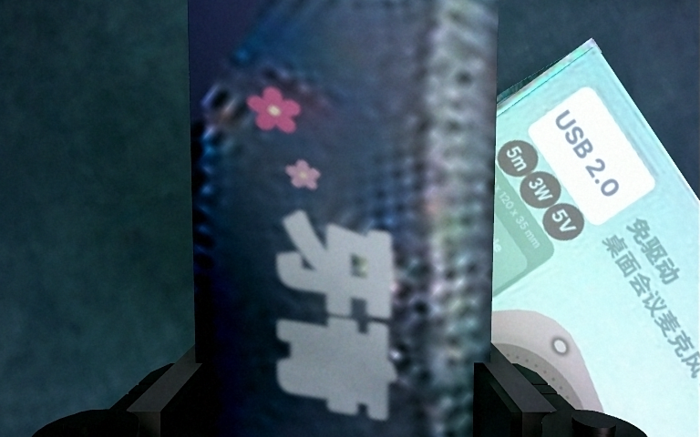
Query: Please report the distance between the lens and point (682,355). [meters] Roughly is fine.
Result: About 0.17 meters from the camera.
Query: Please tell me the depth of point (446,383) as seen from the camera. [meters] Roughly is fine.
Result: I'd say 0.09 meters.
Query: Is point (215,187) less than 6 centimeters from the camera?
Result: no
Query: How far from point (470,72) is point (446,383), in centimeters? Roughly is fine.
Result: My estimate is 6 centimeters.
